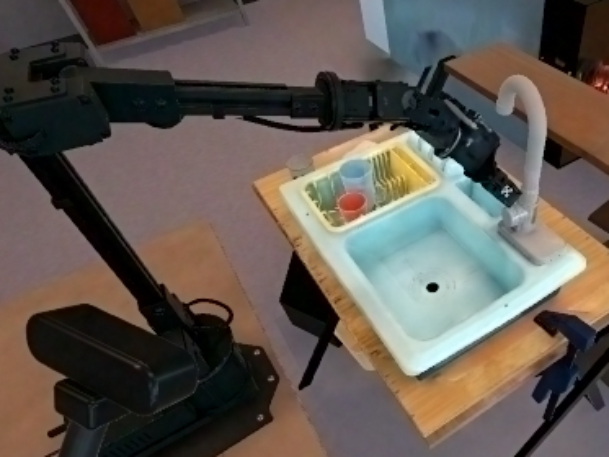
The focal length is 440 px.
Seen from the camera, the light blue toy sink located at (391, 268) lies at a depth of 24 inches.
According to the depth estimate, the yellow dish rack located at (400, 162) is 27 inches from the camera.
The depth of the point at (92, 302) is 32 inches.
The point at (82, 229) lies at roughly 17 inches from the camera.
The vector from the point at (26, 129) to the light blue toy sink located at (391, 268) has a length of 16 inches.
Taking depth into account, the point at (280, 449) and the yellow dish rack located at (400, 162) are 17 inches apart.
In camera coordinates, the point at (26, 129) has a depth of 13 inches.
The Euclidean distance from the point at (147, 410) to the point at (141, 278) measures 10 inches.
